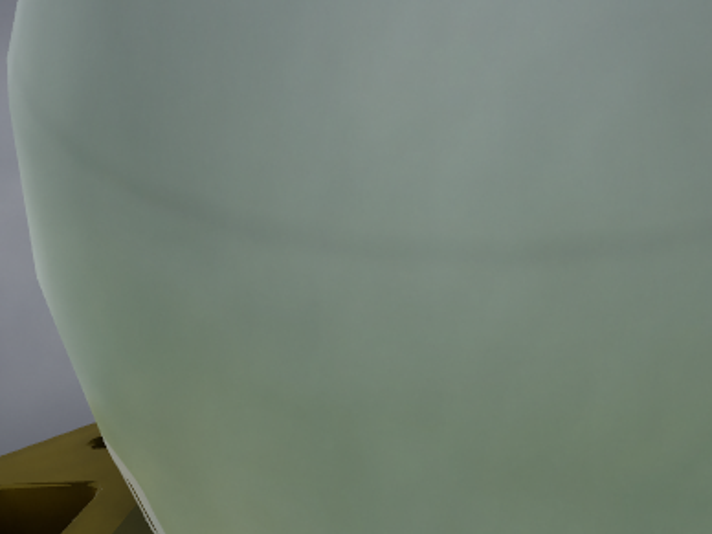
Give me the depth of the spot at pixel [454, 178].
About 3 cm from the camera.

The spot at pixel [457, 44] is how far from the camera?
I'd say 3 cm.

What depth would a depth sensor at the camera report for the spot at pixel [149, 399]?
Its depth is about 4 cm.

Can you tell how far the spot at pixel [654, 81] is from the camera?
I'd say 3 cm.

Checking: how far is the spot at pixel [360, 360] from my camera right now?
About 3 cm from the camera.

